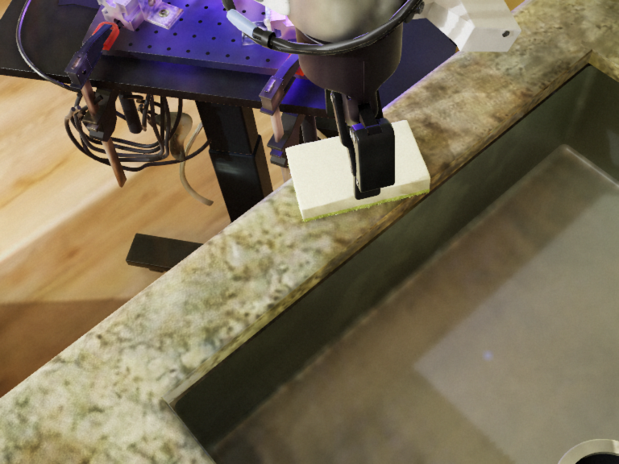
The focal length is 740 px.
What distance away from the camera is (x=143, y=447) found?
0.563 meters

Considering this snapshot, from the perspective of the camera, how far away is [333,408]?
724mm

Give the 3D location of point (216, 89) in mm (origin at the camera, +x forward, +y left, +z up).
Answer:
(898, 112, 172)

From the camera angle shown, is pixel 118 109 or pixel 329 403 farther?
pixel 118 109

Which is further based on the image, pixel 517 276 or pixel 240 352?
pixel 517 276

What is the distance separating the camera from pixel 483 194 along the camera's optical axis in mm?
780

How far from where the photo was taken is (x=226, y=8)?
51.4cm

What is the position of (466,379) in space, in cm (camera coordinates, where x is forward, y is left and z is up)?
(72.9, -15.4, -14.4)

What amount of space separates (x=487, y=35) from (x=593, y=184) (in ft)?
1.351

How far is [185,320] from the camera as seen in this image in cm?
61.4

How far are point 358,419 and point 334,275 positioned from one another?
6.28 inches

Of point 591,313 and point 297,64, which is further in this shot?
point 297,64

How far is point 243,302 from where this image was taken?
2.028ft

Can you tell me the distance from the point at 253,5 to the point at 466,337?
19.60 inches

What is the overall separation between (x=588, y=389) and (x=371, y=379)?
0.681ft

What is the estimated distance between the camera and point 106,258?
164.5cm

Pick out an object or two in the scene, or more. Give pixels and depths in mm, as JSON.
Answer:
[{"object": "cord", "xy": [26, 7], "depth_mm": 961}]

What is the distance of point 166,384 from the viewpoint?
587mm
